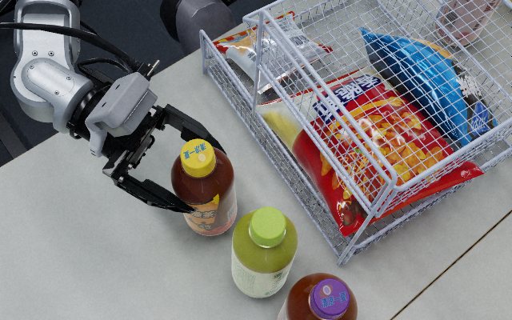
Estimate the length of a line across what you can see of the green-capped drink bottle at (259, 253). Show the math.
True size ~ 5.5 cm
Opposite edges: (232, 248), (293, 260)
Apparent size = sqrt((293 - 232)**2 + (260 - 248)**2) = 62 px
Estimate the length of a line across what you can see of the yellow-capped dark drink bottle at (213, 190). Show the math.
True size ~ 5.2 cm
Opposite edges: (180, 199), (235, 185)
Apparent size = sqrt((235 - 180)**2 + (199 - 185)**2) = 57 px
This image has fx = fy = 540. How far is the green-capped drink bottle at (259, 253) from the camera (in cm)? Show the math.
Depth = focal length * true size / apparent size = 540 * 5.5 / 62 = 47.9 cm
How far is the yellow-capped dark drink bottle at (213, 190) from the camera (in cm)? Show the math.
Depth = focal length * true size / apparent size = 540 * 5.2 / 57 = 49.3 cm
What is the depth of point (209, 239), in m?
0.603
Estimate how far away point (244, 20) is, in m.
0.498
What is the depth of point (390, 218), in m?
0.624
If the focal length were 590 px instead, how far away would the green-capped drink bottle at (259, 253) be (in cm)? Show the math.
Depth = focal length * true size / apparent size = 590 * 5.5 / 62 = 52.3 cm
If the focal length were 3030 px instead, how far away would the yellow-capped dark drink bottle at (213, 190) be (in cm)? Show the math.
Depth = focal length * true size / apparent size = 3030 * 5.2 / 57 = 276.4 cm
